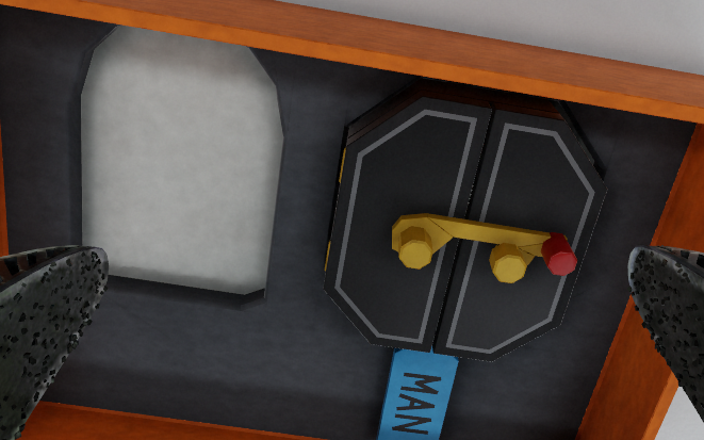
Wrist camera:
Q1. Less than 94 mm between the lens and the black case located at 403,146?
A1. no

Q2. Which is further into the scene, point 552,120 or point 377,359?
A2. point 377,359

Q3. Which is closest to the camera between point 22,229 and point 649,104?
A3. point 649,104

Q4. i need the depth for point 53,116
Use mm.
A4. about 195 mm

Q5. What's the 3D distance point 53,116 to the black case located at 403,146 (mm)?
A5. about 105 mm

Q6. Report the depth value at point 645,196. Use mm.
A6. about 198 mm

